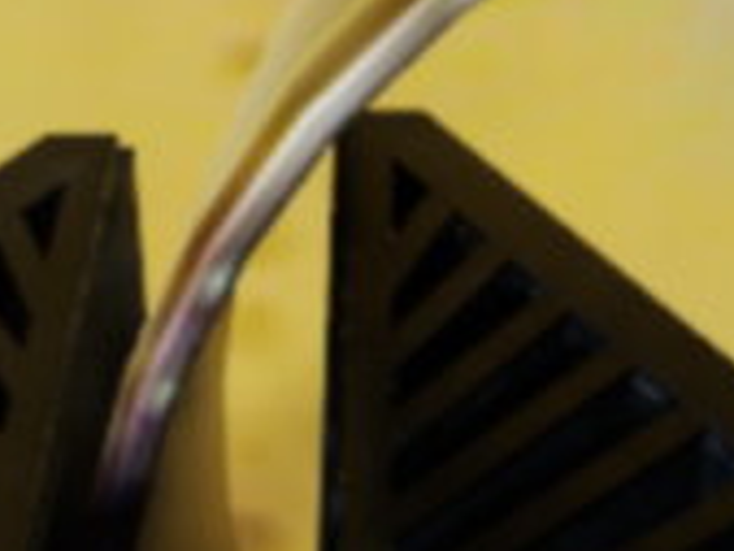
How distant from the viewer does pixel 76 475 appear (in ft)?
0.232

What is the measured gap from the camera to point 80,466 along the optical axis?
72mm

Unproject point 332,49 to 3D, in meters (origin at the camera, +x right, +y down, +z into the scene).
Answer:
(-0.001, -0.006, 0.061)

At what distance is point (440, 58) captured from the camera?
0.491ft

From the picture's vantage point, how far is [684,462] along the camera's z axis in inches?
2.66

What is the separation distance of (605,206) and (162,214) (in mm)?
30

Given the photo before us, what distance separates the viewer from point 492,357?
70 mm

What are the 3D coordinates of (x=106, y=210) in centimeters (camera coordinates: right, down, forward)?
(-0.9, -0.2, 7.9)

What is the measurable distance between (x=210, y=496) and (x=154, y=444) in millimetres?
18

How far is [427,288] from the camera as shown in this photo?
7.6cm

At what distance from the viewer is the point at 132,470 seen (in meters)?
0.067

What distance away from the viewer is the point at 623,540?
6.7 cm

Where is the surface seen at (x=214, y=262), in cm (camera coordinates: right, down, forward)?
(-0.4, 0.0, 6.4)

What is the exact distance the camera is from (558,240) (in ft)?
0.246
